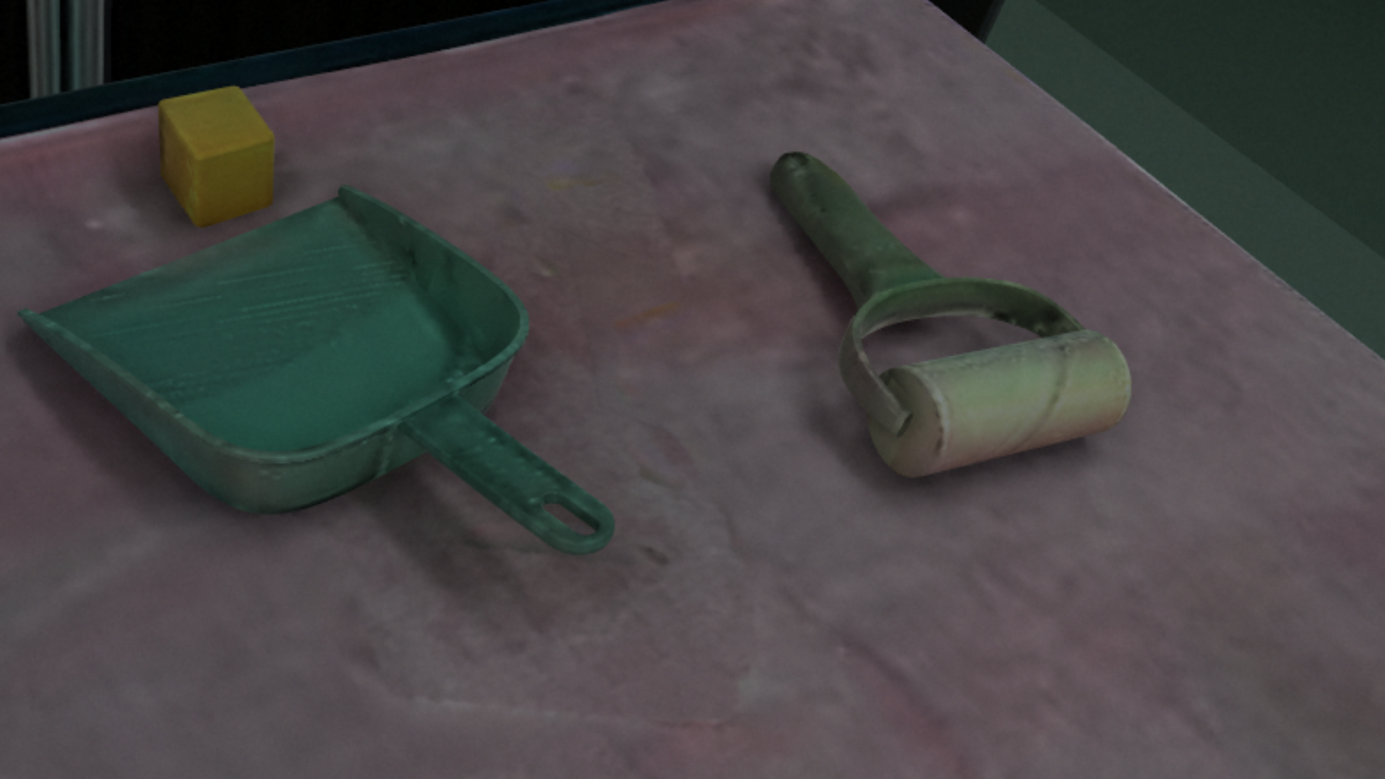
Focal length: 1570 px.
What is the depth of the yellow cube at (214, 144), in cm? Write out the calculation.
Real size: about 4.7 cm
Edge pixels: (204, 92), (230, 218)
Size in the image = sqrt((230 - 204)^2 + (218 - 92)^2) = 129 px
Depth = focal length * real size / size in the image = 1570 * 4.7 / 129 = 57.2 cm
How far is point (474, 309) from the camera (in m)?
0.58
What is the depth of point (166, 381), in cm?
52.9
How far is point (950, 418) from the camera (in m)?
0.57
